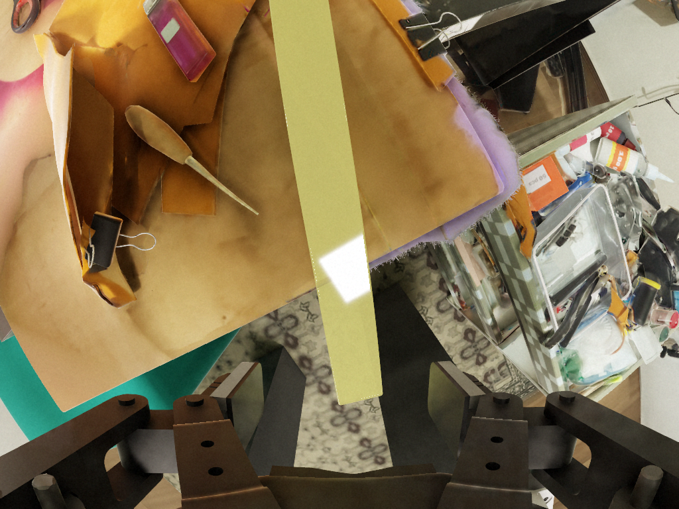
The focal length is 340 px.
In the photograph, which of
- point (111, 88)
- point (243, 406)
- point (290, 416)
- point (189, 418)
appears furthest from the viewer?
point (290, 416)

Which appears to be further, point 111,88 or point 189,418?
point 111,88

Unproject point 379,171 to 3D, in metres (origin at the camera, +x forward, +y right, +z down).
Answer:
(0.208, 0.025, -0.052)

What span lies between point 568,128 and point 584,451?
175.2 centimetres

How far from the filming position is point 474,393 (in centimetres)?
8.7

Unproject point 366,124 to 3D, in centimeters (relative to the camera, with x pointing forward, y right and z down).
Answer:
(20.3, 1.7, -8.2)

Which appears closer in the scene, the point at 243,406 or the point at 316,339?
the point at 243,406

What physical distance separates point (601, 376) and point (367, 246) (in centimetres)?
46.4

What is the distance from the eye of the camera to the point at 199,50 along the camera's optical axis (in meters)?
0.172

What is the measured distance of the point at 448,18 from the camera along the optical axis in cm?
21.0

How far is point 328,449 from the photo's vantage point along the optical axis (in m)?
1.151

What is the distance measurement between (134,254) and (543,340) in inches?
19.19

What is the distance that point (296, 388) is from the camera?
0.966 metres

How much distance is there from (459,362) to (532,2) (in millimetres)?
1095

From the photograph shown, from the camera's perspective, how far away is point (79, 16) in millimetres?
176

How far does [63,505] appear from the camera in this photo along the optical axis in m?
0.034

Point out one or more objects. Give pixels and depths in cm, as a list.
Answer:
- yellow green ruler (339,301): 22.3 cm
- wooden handled awl (142,120): 18.2 cm
- white glue bottle (626,162): 35.7 cm

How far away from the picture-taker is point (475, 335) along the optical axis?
1077mm
